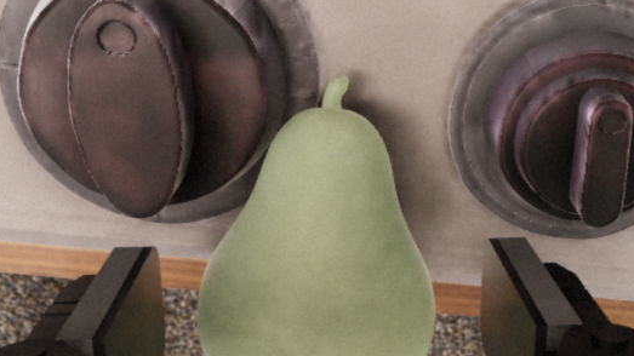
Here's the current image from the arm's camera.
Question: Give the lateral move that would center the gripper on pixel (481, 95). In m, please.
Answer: 0.030 meters to the right.

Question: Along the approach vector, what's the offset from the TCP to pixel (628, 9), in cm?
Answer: Approx. 1.0 centimeters.

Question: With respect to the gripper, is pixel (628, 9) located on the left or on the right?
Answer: Right.

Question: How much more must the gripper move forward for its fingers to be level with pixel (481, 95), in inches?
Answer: Approx. 0.5 inches.

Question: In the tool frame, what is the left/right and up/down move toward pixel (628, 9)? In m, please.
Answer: 0.054 meters to the right / 0.050 meters up.

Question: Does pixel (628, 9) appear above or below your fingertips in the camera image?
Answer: Above.

